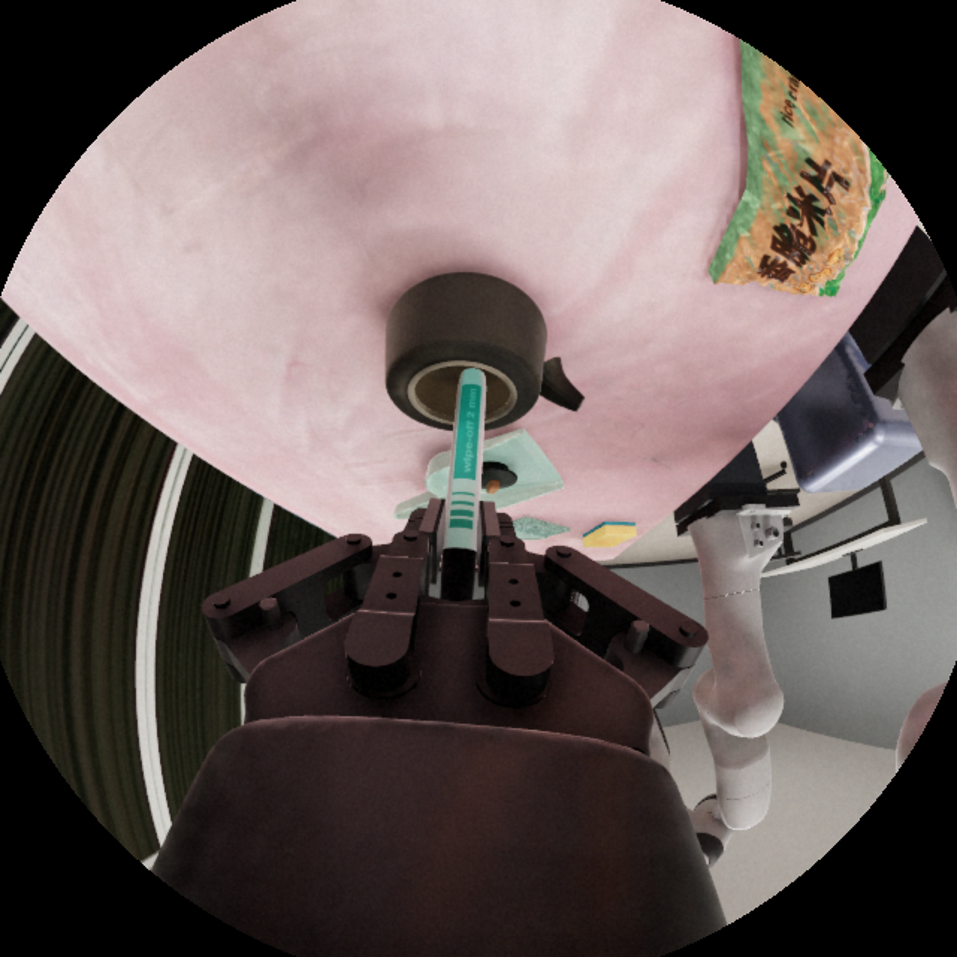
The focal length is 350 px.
I need the distance between the fingertips and the black container seen at (435, 319). [m] Answer: 0.097
